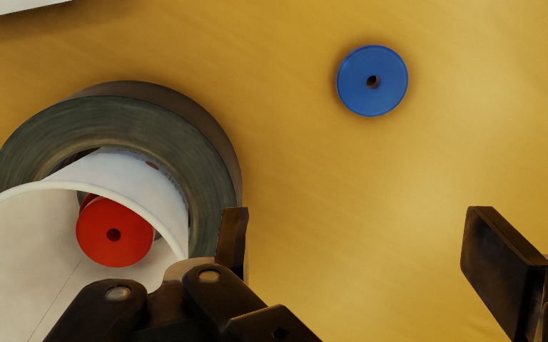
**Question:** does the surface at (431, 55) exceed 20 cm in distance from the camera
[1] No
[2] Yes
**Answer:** 2

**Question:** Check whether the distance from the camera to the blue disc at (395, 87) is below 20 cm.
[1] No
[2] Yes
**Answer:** 1

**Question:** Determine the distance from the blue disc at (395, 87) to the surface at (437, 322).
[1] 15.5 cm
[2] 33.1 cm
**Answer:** 1

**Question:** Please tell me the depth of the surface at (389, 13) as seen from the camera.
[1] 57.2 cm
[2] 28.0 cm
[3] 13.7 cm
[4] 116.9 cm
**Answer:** 2

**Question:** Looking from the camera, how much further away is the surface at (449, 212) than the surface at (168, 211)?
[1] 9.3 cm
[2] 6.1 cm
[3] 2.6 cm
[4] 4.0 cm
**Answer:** 1

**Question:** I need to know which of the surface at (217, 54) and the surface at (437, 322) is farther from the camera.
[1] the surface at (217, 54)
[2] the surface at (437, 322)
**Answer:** 2

